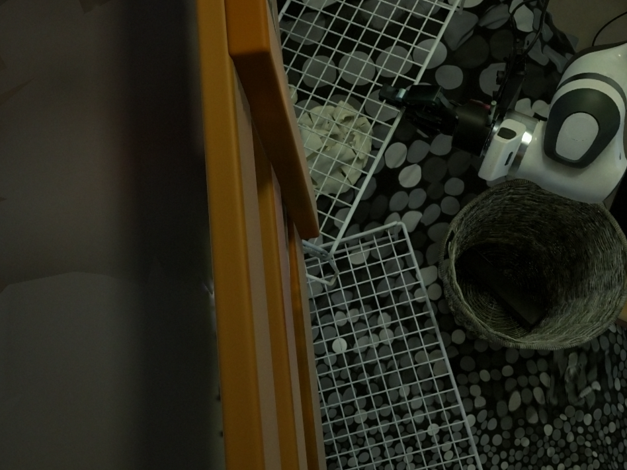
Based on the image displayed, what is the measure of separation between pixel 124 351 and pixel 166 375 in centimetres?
3.3

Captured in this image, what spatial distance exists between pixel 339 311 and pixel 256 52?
100.5 cm

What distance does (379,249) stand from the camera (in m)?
1.436

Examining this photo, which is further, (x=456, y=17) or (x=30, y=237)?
(x=456, y=17)

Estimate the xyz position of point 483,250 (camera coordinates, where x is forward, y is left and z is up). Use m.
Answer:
(1.374, -0.331, -0.029)

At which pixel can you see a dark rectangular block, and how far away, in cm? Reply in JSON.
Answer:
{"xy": [500, 290], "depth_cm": 132.4}

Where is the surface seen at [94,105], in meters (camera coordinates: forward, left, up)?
(0.561, 0.173, 0.103)

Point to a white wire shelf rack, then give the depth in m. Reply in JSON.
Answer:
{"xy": [354, 237], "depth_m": 1.247}

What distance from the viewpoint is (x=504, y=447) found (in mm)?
1296

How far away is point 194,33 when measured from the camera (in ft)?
1.923

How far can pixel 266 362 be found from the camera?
0.400 meters

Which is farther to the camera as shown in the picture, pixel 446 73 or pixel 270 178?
pixel 446 73

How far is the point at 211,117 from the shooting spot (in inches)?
15.85

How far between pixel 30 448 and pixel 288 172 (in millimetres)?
279

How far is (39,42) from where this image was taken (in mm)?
576

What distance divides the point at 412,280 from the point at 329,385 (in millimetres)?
257

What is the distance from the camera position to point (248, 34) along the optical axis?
1.362 ft

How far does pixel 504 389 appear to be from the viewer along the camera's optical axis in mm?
1306

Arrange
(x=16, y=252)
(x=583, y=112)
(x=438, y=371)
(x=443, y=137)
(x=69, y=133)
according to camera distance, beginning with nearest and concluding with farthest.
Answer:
(x=16, y=252), (x=69, y=133), (x=583, y=112), (x=438, y=371), (x=443, y=137)

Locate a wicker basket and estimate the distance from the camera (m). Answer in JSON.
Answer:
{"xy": [567, 314], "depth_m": 1.235}
